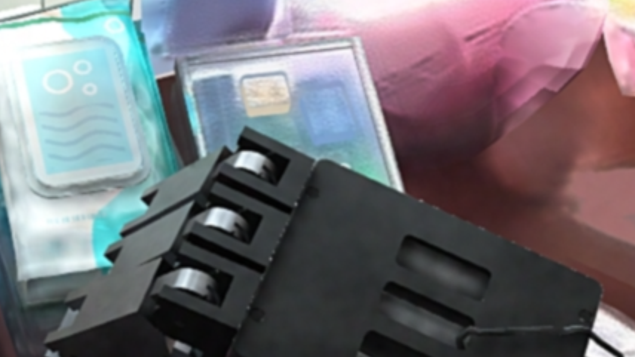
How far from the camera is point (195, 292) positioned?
62.4 cm

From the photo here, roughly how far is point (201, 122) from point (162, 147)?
25 millimetres

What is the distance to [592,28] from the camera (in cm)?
107.1

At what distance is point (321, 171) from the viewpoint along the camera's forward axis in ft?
2.217

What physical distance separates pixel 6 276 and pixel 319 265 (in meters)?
0.324

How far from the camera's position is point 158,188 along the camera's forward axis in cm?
71.2

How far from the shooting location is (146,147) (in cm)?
91.9

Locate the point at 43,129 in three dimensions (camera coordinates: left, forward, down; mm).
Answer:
(144, 913, -26)

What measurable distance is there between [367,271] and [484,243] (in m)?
0.052

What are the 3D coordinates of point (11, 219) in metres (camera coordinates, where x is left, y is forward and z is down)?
(0.158, 0.895, 0.022)

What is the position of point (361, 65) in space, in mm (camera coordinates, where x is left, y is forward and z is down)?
(-24, 967, -62)

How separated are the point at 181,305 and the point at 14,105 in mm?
338

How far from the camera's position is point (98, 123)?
92.0 cm

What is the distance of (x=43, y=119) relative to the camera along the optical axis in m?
0.917

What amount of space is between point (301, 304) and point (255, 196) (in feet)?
0.160

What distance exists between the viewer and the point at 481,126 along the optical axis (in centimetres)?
103.7

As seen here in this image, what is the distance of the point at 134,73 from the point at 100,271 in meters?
0.114

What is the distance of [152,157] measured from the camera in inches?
36.17
